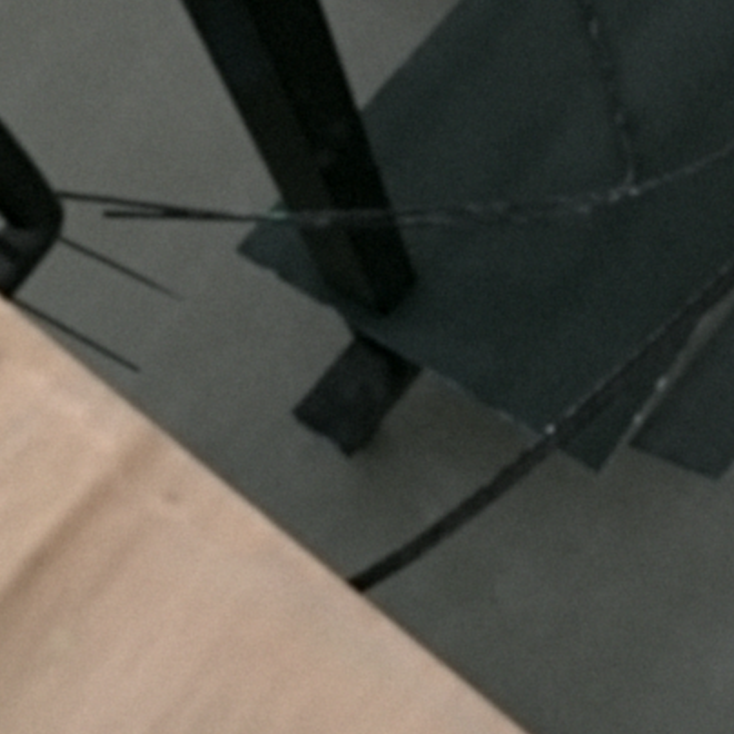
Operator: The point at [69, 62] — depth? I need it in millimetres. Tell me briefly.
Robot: Depth: 1405 mm.
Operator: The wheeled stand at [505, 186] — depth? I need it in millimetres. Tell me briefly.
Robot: Depth: 909 mm.
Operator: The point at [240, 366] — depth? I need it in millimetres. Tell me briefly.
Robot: Depth: 1129 mm.
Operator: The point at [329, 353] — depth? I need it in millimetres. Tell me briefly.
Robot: Depth: 1110 mm.
